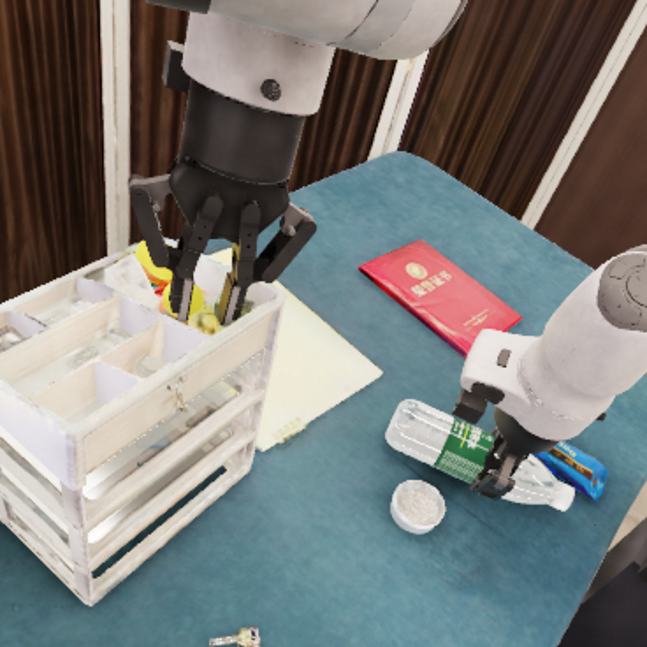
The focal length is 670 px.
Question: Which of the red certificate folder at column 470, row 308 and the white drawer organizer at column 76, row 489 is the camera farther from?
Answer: the red certificate folder

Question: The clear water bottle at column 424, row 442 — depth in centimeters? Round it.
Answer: 73 centimetres

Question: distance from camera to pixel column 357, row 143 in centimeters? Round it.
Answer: 135 centimetres

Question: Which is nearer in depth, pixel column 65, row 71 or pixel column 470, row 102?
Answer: pixel column 65, row 71

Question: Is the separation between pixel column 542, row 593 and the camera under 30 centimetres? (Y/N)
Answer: N

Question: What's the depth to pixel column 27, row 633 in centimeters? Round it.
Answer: 54 centimetres

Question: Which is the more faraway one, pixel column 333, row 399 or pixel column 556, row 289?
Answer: pixel column 556, row 289

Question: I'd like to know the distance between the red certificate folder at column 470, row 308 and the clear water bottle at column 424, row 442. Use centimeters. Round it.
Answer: 33 centimetres

